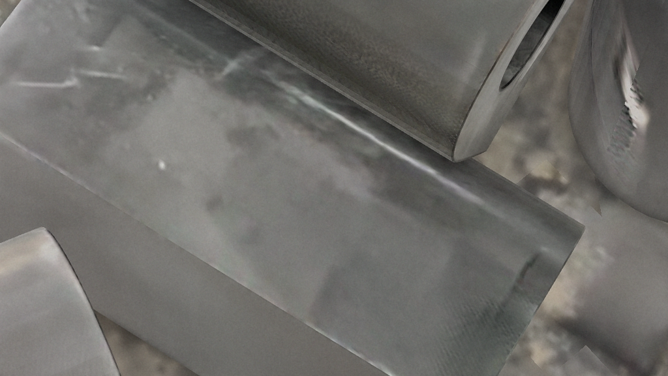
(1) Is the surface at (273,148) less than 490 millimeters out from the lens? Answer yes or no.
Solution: No
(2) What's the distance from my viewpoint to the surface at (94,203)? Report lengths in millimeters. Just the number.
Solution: 909
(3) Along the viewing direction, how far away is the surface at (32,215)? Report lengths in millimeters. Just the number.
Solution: 966
